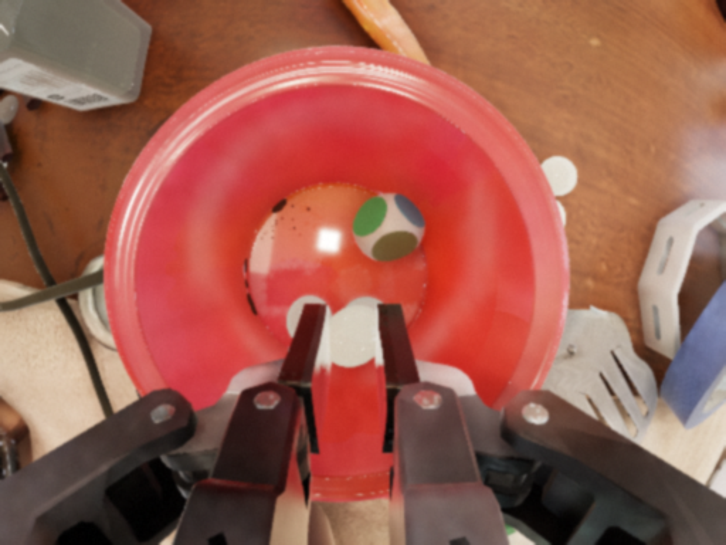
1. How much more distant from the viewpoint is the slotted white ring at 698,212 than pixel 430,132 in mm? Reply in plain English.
Just about 25 millimeters.
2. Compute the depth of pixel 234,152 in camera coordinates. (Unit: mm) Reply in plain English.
I'd estimate 106 millimeters.
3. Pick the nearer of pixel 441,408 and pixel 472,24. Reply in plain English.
Pixel 441,408 is closer to the camera.
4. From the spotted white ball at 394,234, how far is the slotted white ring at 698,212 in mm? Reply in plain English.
It's about 163 millimeters.
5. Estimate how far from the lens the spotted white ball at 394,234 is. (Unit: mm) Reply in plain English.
118 millimeters.
